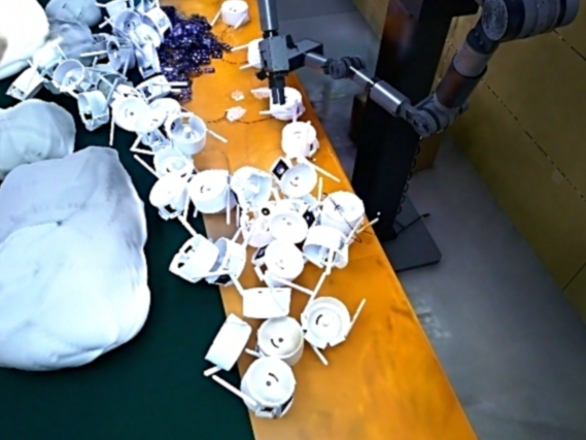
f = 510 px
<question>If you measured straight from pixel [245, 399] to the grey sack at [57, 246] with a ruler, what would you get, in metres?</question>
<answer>0.51</answer>
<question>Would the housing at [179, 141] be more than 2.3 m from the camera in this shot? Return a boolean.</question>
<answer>False</answer>
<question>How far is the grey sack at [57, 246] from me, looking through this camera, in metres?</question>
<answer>1.08</answer>
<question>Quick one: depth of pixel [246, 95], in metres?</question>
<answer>1.63</answer>
